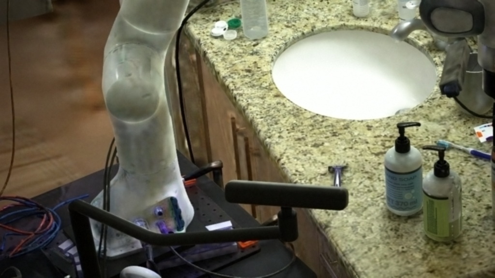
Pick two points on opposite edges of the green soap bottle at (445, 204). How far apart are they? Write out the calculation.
True span ≈ 6.8 cm
Endpoints: (423, 206), (462, 204)
Span in the image = √((462 − 423)² + (206 − 204)²) = 39 px
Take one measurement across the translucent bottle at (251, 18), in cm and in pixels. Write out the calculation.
True span ≈ 5.7 cm
Endpoints: (242, 20), (267, 17)
Span in the image = √((267 − 242)² + (20 − 17)²) = 25 px
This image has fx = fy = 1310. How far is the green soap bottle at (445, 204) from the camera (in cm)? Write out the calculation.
Distance from the camera = focal length × true span ÷ span in the image = 1310 × 6.8 ÷ 39 = 228.4 cm
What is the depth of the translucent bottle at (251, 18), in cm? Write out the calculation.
Distance from the camera = focal length × true span ÷ span in the image = 1310 × 5.7 ÷ 25 = 298.7 cm
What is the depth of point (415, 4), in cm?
281.7
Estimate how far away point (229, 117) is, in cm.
305.3
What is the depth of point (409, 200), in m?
2.366
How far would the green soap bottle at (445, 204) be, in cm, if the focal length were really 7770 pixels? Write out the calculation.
Distance from the camera = focal length × true span ÷ span in the image = 7770 × 6.8 ÷ 39 = 1354.8 cm
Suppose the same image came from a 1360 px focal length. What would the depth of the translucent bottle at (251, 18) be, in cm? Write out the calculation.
Distance from the camera = focal length × true span ÷ span in the image = 1360 × 5.7 ÷ 25 = 310.1 cm
